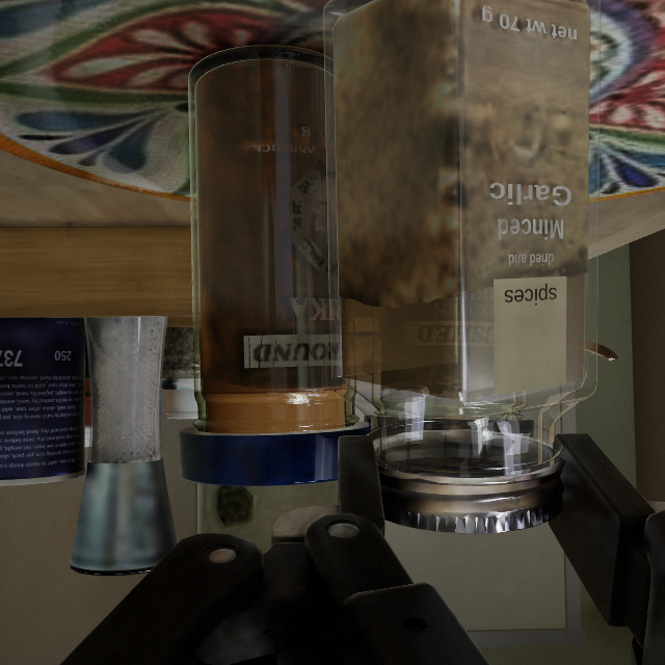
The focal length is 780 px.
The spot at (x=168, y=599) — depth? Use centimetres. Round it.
10 cm.
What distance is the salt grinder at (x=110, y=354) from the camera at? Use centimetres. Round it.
46 cm.
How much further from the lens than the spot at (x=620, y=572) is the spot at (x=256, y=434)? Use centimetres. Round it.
5 cm.
